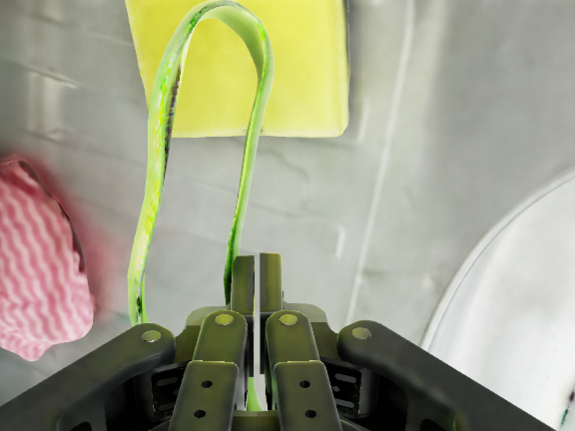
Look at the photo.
The distance from the camera to the pink striped cloth at (21, 299) is 30 centimeters.
The camera is separated from the spot at (497, 224) by 25 centimeters.
From the viewpoint of this photo, the spot at (548, 250) is 36 centimeters away.
From the viewpoint of this photo, the spot at (103, 153) is 31 centimeters away.
distance from the spot at (103, 153) to the pink striped cloth at (21, 299) is roughly 8 centimeters
The z-distance from the camera to the spot at (154, 73) is 25 centimeters.
The spot at (260, 3) appears at a camera distance of 23 centimeters.
